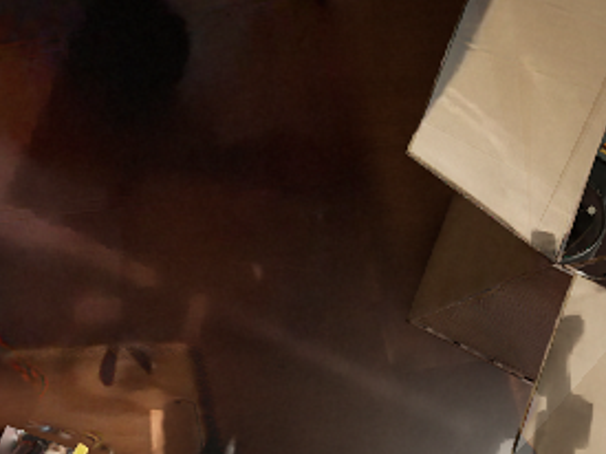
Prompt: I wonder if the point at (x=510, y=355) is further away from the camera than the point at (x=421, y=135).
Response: Yep

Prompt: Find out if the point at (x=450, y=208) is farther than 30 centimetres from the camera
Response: Yep

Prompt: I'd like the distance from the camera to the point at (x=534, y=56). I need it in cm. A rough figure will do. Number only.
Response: 58

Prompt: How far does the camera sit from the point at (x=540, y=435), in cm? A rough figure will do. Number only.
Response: 54

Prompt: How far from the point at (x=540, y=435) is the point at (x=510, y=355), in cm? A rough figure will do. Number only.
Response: 19

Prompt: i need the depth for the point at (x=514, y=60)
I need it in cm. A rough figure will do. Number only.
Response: 57

